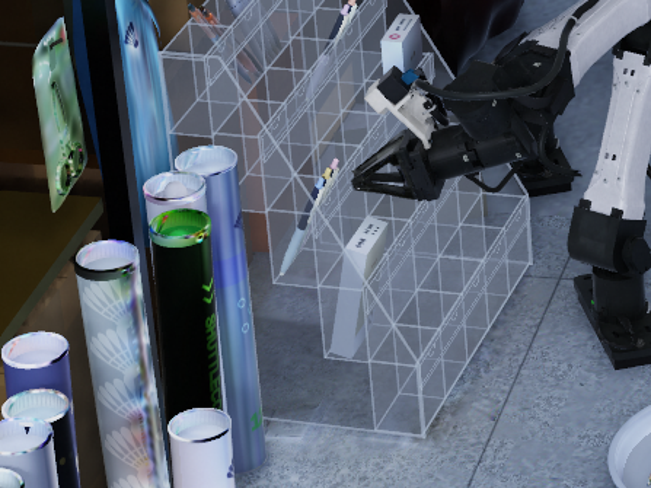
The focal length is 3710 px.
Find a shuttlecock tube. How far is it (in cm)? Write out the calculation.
Position in the image: (139, 424)
Edges: (95, 403), (157, 394)
Span in the image = √((157 - 95)² + (403 - 394)²) = 63 px
True span ≈ 6.7 cm
Distance = focal length × true span / span in the image = 3710 × 6.7 / 63 = 394.6 cm
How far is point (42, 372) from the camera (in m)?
3.732
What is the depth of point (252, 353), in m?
4.213
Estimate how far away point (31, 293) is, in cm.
396.1
